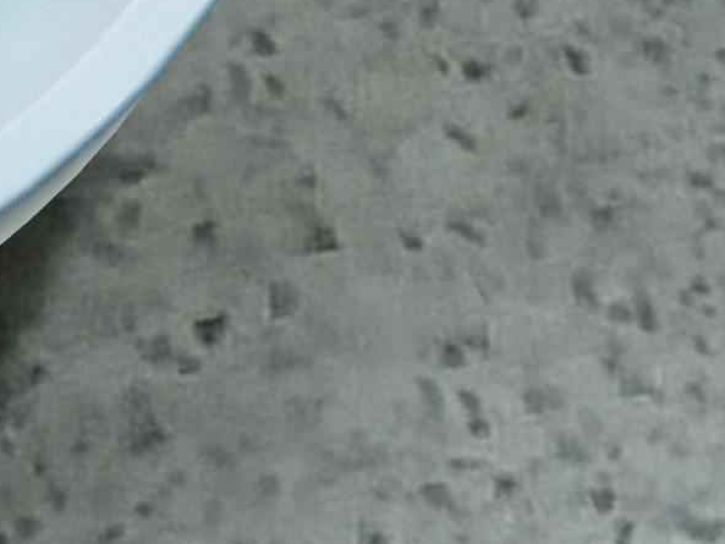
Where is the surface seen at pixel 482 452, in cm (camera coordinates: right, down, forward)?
(1.4, 2.2, 40.4)

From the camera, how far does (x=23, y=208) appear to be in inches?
13.65

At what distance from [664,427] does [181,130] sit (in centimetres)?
7.2

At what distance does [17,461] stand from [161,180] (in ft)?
0.136

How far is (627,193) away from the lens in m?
0.420

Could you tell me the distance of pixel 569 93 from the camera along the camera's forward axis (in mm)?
426

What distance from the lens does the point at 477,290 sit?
414mm

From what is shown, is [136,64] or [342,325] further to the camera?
[342,325]

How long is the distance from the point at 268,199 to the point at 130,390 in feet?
0.101

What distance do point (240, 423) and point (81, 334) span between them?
0.023 m

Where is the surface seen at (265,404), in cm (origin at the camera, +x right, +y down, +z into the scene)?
(-1.2, 1.6, 40.6)

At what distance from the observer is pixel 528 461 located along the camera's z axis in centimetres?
40.3

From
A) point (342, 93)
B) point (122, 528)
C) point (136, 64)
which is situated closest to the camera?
point (136, 64)

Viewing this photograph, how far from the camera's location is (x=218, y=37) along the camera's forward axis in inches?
16.91

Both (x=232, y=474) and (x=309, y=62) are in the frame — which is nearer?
(x=232, y=474)

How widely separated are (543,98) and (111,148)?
0.055m

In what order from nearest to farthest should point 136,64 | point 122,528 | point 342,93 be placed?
point 136,64 < point 122,528 < point 342,93

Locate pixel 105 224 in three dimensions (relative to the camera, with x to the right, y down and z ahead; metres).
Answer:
(-0.032, -0.006, 0.417)

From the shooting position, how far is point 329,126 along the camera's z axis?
1.390ft

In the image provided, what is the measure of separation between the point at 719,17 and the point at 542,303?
47mm

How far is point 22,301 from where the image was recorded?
1.353 feet

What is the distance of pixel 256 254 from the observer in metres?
0.416

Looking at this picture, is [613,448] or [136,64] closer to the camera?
[136,64]
